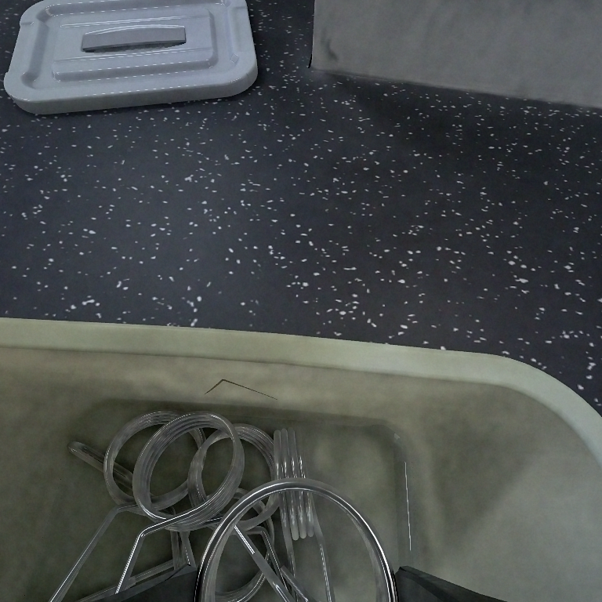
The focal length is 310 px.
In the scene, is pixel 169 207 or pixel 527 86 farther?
pixel 527 86

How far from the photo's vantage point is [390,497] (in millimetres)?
213

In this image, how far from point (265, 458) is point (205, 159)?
0.955 ft

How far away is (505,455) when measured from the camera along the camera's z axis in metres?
0.13

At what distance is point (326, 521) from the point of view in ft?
0.68

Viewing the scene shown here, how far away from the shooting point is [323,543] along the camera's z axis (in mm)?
158

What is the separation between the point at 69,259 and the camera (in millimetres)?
283

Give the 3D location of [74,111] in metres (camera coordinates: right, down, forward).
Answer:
(-0.255, -0.212, 0.353)

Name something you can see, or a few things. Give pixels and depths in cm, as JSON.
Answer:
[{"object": "silver spring clip", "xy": [346, 503], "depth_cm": 9.8}]

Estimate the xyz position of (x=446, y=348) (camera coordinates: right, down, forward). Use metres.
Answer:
(0.119, 0.039, 0.258)

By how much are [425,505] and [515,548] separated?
0.08m

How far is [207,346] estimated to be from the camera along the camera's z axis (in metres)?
0.10

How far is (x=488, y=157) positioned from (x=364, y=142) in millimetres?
133

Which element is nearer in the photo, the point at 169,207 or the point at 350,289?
the point at 350,289

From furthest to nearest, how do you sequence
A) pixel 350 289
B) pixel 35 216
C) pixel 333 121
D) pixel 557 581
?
pixel 333 121 → pixel 35 216 → pixel 350 289 → pixel 557 581

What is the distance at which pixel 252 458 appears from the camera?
221 millimetres

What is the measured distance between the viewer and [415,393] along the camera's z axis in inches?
4.96

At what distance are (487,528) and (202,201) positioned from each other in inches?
12.49
